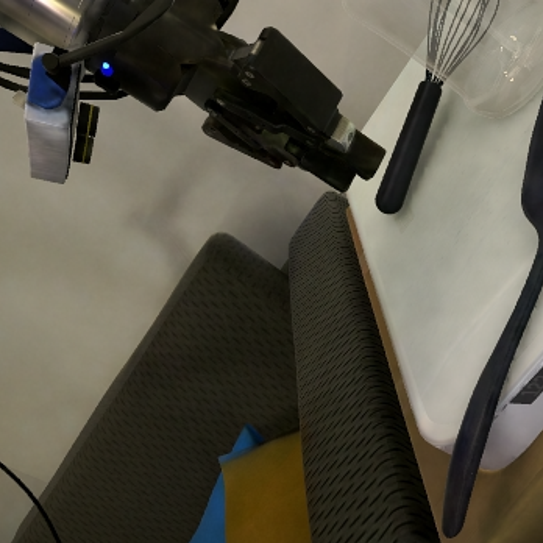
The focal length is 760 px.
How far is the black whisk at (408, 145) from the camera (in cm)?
67.5
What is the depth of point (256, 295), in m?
1.00
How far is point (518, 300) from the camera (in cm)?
39.6
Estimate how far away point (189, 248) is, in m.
1.18
